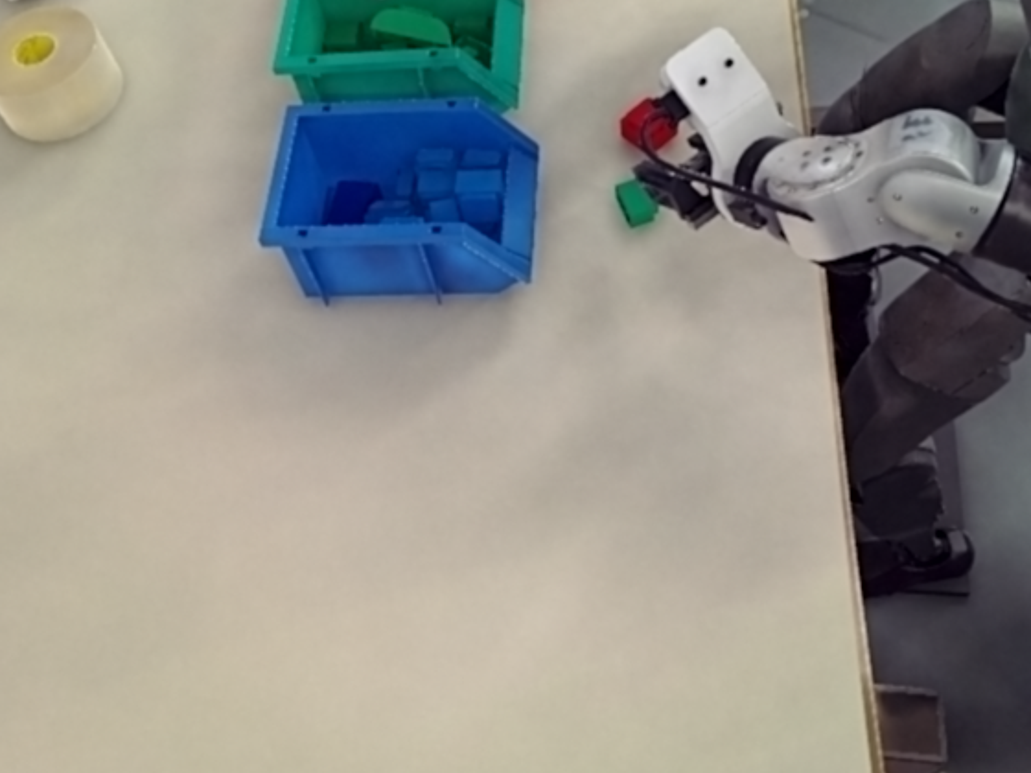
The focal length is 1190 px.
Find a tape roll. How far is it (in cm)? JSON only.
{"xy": [59, 46], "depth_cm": 94.2}
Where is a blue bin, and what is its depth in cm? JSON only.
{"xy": [315, 138], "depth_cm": 85.2}
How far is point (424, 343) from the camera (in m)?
0.818
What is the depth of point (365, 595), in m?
0.726
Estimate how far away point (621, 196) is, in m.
0.848
